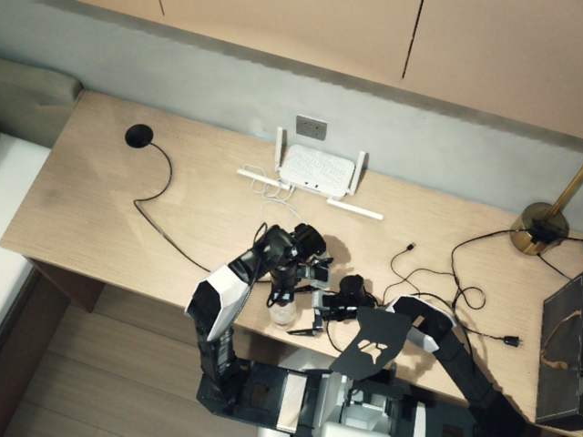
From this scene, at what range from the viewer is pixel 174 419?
225.7cm

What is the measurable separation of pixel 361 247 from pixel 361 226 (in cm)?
6.4

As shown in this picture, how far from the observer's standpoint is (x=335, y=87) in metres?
1.524

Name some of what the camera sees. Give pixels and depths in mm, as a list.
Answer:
- gift bag (580, 340): 1373 mm
- dark wall socket plate (311, 127): 1698 mm
- white router (327, 176): 1773 mm

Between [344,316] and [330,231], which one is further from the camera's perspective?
[330,231]

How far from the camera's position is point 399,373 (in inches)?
62.22

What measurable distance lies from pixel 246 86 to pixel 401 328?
33.13 inches

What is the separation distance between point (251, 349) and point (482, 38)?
174.1cm

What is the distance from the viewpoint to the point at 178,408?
2273 mm

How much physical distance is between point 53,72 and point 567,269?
160.9cm

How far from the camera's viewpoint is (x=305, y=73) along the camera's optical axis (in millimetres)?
1512

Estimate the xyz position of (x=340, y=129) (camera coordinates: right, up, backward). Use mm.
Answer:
(132, 241, -1683)

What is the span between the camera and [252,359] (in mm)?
2345

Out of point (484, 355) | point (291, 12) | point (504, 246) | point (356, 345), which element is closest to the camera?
point (291, 12)

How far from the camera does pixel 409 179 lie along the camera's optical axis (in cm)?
179.6

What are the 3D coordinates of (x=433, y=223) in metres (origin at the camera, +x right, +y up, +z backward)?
(0.400, -0.014, -1.752)

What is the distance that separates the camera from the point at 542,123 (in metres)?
0.950

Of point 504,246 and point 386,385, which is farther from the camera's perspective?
point 504,246
